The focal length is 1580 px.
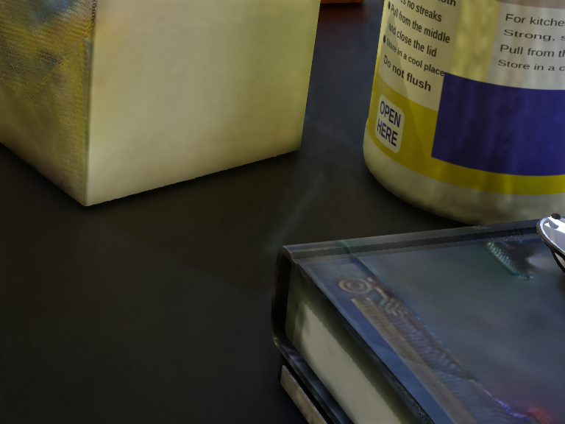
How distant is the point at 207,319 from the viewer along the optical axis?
0.562 m

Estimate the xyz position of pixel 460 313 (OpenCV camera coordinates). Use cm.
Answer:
(5.4, 3.1, 48.1)

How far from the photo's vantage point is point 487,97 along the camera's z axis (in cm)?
62.0

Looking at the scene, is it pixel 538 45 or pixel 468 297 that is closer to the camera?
pixel 468 297

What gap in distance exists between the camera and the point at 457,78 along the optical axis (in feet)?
2.038

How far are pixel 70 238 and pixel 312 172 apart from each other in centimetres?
12.2

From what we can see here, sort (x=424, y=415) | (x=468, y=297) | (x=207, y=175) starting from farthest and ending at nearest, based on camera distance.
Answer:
(x=207, y=175) > (x=468, y=297) > (x=424, y=415)

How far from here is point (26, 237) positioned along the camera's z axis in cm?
60.1

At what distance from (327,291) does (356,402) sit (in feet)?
0.115

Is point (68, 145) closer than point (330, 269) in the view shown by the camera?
No

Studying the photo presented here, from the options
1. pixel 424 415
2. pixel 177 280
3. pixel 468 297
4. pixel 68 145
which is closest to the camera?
pixel 424 415

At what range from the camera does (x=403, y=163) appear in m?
0.651

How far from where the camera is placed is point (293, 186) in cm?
66.3

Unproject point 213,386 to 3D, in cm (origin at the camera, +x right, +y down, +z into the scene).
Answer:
(-2.3, 5.8, 52.5)

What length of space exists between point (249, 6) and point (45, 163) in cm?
10.4

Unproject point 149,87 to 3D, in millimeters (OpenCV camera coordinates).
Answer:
(-52, -49, 619)

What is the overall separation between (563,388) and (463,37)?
203 millimetres

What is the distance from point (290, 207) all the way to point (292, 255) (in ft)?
0.469

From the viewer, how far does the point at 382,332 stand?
18.36 inches

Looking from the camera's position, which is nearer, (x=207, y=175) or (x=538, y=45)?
(x=538, y=45)

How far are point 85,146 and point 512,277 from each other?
0.624ft

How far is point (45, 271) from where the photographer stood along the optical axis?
1.900ft

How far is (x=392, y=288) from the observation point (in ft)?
1.609
